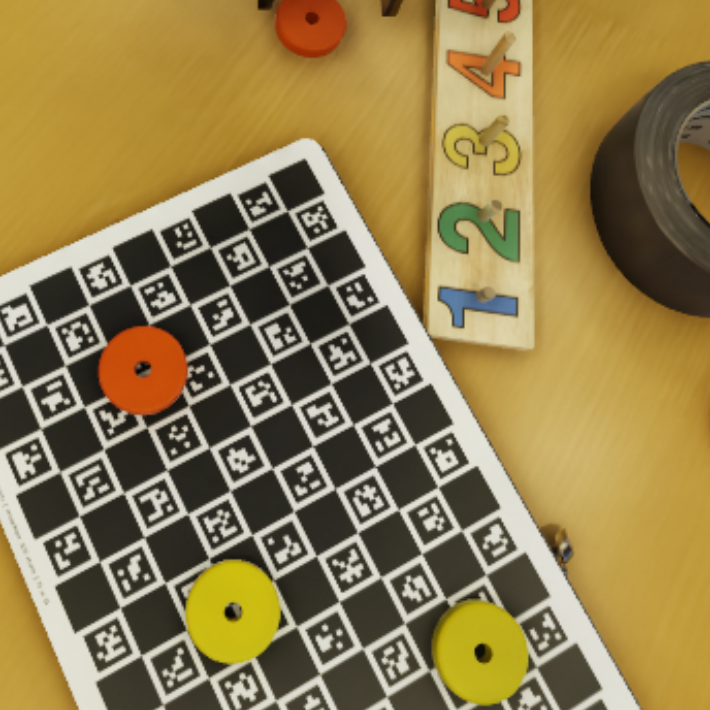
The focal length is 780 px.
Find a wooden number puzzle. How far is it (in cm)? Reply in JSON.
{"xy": [494, 221], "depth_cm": 38.8}
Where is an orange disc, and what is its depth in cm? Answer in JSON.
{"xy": [162, 389], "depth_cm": 33.3}
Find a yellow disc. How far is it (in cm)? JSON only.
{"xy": [263, 626], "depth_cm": 31.1}
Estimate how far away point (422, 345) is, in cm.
35.4
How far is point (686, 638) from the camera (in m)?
0.351
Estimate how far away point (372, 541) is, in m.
0.330
